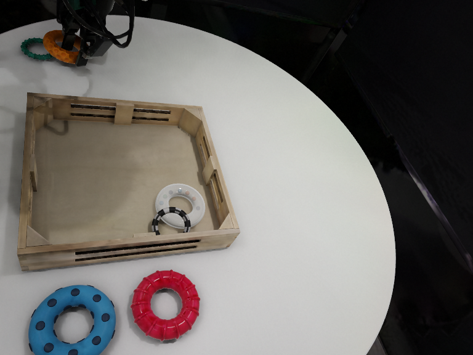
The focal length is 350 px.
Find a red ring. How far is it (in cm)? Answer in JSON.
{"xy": [148, 325], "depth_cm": 44.6}
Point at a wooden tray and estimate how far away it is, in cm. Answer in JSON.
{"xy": [127, 151], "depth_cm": 62.5}
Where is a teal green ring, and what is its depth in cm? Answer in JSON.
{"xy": [44, 57], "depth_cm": 68.2}
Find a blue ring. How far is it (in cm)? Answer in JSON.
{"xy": [101, 332], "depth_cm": 42.2}
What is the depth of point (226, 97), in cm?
82.7
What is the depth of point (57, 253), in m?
0.44
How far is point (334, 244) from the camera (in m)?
0.67
